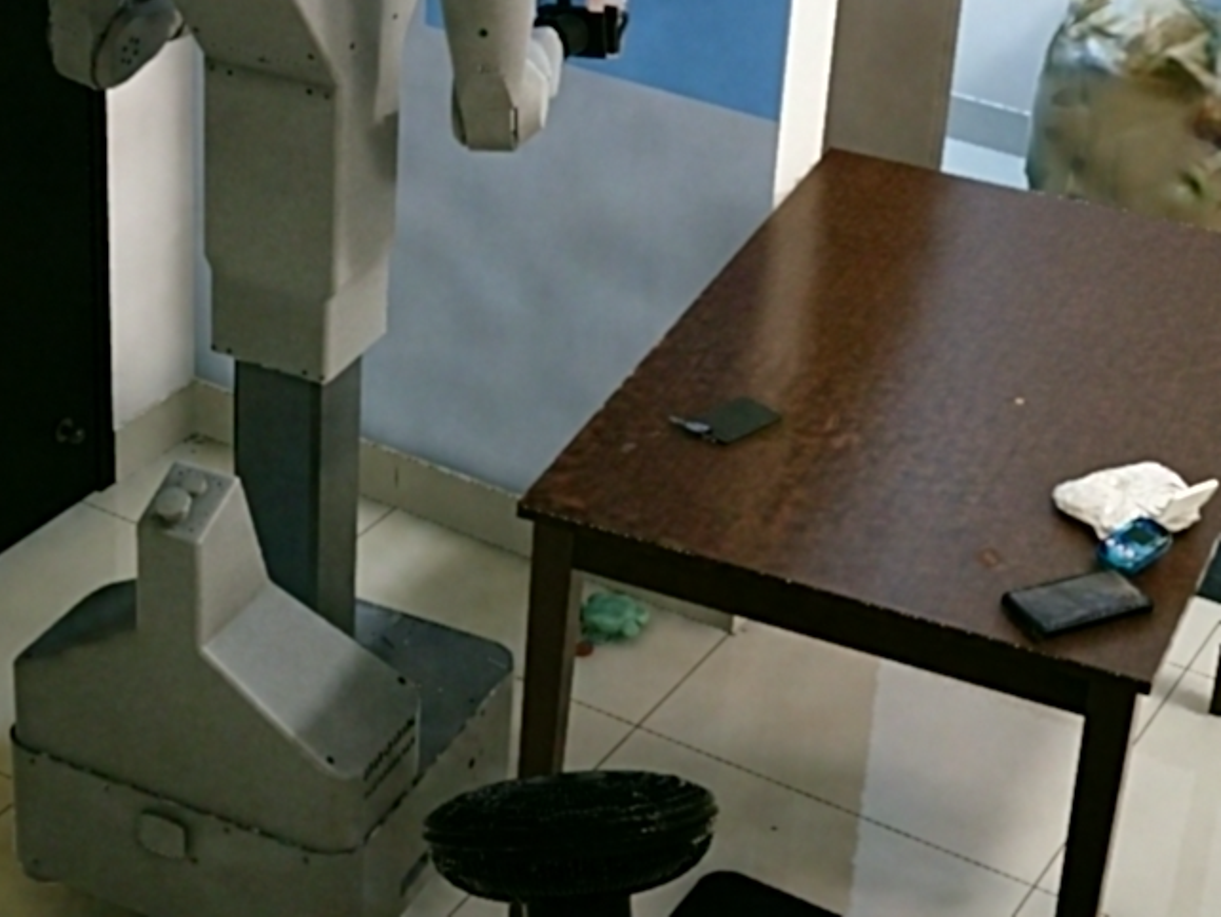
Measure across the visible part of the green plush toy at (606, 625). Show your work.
True size: about 8.3 cm
Endpoints: (584, 623), (639, 629)
Size in the image = sqrt((639 - 584)^2 + (629 - 623)^2) = 55 px
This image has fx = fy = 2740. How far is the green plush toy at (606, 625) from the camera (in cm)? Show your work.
Depth = focal length * true size / size in the image = 2740 * 8.3 / 55 = 413.5 cm
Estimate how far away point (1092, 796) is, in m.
2.903
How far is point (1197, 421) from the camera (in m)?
3.293
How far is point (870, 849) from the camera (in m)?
3.698
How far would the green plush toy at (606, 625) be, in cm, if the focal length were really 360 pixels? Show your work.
Depth = focal length * true size / size in the image = 360 * 8.3 / 55 = 54.3 cm
